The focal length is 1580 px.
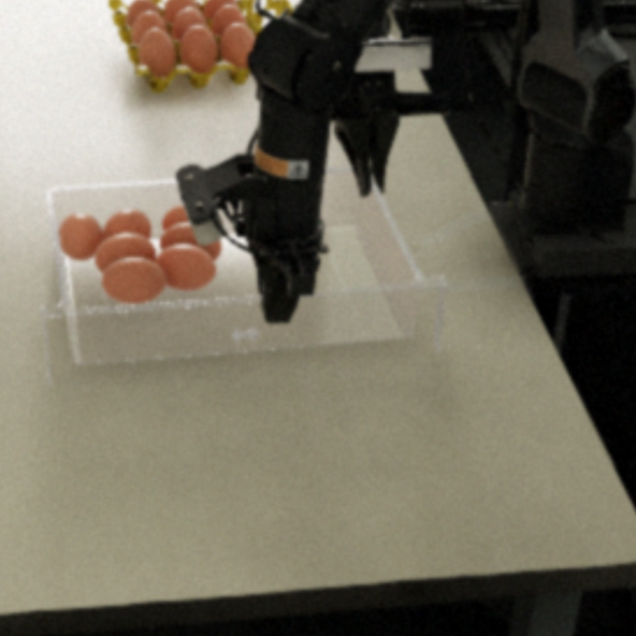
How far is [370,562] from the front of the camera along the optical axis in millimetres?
1173

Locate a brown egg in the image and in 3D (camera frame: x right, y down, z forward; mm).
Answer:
(138,279), at (-161, -34, 1416)

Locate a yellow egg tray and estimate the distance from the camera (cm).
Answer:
(244,73), 181.0 cm

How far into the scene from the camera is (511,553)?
1.189 m

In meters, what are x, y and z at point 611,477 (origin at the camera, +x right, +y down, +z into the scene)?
(0.235, 0.128, 1.272)

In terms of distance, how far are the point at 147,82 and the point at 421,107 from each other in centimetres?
39.7

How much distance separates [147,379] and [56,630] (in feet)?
0.961

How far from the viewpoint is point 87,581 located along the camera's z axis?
1142 mm

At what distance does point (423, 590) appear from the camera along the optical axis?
116.5 centimetres

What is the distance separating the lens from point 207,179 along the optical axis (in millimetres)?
1277

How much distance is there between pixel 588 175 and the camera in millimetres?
1477

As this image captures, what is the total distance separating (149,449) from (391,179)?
0.513 m

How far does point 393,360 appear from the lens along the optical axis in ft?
4.584

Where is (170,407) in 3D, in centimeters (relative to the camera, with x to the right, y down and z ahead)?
(-12.4, 7.5, 132.7)

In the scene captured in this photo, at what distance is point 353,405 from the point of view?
134.0cm
